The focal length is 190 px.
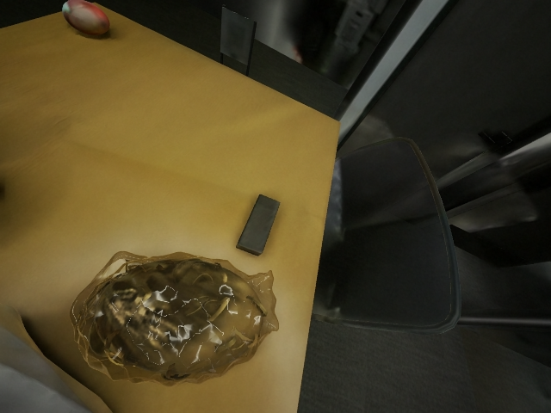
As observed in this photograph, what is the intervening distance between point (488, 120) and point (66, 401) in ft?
5.68

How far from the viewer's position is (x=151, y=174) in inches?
15.66

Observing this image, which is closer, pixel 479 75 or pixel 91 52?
pixel 91 52

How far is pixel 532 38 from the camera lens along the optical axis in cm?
77.5

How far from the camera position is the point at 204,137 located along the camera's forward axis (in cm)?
48.7

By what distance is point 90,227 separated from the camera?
1.055 ft

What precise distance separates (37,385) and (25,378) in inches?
0.44

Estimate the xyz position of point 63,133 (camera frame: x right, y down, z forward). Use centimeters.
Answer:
(-43.2, -14.8, 38.3)

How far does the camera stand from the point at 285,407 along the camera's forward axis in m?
0.29

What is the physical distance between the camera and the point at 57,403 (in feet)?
0.54

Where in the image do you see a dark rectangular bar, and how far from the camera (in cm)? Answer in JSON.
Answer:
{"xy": [250, 239], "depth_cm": 36.5}

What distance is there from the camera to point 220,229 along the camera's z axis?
386 mm

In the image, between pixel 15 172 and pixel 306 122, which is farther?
pixel 306 122

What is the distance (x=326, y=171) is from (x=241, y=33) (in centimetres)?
68.2

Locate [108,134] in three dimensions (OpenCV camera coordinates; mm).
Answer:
(-366, -157, 411)

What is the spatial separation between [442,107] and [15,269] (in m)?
1.65

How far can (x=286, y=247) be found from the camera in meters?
0.41

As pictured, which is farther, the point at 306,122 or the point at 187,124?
the point at 306,122
